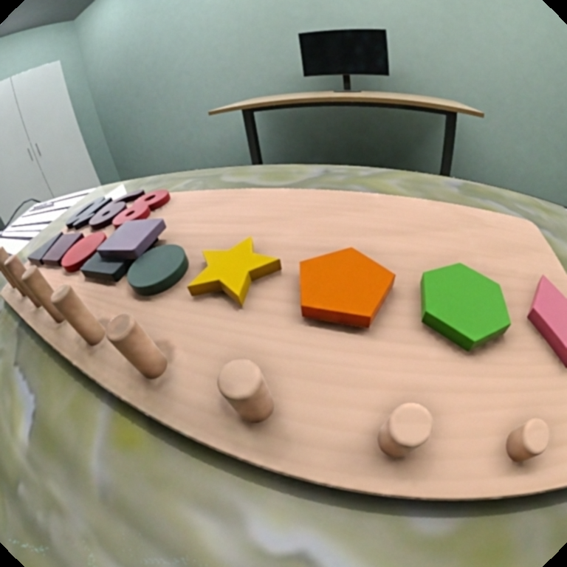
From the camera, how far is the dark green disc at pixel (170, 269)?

10.7cm

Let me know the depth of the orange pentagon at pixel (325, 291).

8.6cm

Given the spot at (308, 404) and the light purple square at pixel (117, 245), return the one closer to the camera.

the spot at (308, 404)

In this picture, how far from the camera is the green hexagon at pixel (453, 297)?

7.6cm

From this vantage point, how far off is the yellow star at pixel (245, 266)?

10.2cm

